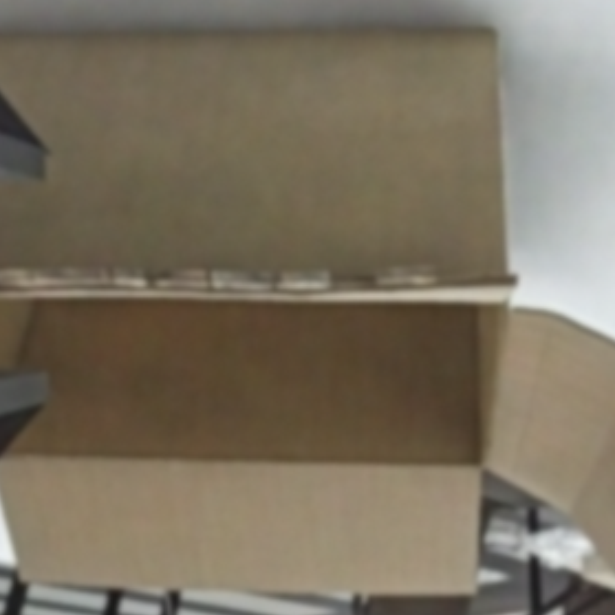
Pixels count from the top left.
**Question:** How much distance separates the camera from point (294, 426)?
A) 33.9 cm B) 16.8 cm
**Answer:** A

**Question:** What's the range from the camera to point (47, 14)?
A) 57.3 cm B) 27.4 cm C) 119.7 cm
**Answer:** B

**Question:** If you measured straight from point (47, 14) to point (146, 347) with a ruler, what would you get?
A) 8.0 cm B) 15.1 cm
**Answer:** B

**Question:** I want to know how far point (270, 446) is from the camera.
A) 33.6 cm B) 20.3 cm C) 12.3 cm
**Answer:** A

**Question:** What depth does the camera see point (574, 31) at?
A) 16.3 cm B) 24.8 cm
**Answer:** B

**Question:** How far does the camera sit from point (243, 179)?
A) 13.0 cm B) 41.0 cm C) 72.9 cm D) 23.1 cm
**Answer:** D

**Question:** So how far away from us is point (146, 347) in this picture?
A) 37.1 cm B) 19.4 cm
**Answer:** A

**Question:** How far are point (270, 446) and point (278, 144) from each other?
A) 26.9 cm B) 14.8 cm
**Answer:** B

